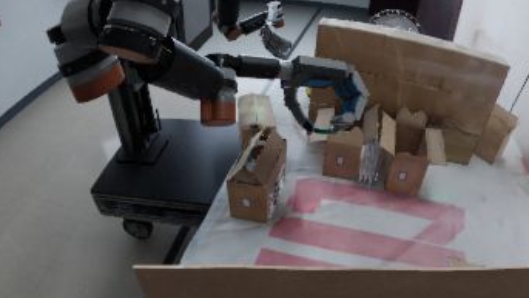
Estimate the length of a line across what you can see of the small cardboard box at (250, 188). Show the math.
Actual size ≈ 24.2 cm
Edge pixels: (241, 219), (268, 136)
Size in pixels = sqrt((268 - 241)^2 + (219 - 136)^2) = 87 px
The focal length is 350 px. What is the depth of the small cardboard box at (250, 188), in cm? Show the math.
Distance = focal length * actual size / size in pixels = 350 * 24.2 / 87 = 97.4 cm
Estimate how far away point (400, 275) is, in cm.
37.7
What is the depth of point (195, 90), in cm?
51.9
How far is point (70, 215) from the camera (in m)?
1.497
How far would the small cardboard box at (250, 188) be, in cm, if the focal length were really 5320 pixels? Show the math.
Distance = focal length * actual size / size in pixels = 5320 * 24.2 / 87 = 1479.8 cm
